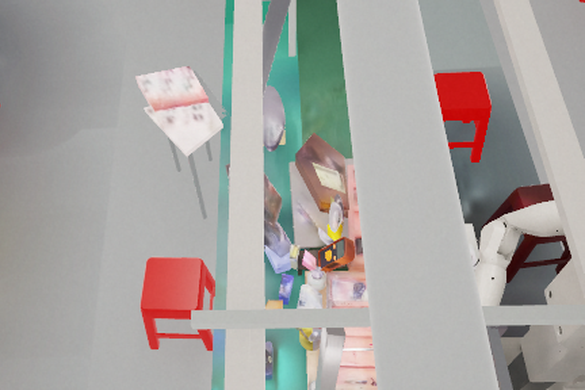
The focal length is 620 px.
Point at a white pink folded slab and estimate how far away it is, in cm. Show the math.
Pixel: (197, 126)
Edge pixels: (165, 134), (198, 104)
Size in pixels = √((198 - 165)² + (134 - 104)²) = 45 px
Real size ≈ 23.0 cm
Depth = focal length × real size / size in pixels = 620 × 23.0 / 45 = 316.9 cm
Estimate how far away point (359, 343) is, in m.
2.31
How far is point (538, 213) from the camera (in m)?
2.01
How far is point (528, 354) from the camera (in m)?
2.31
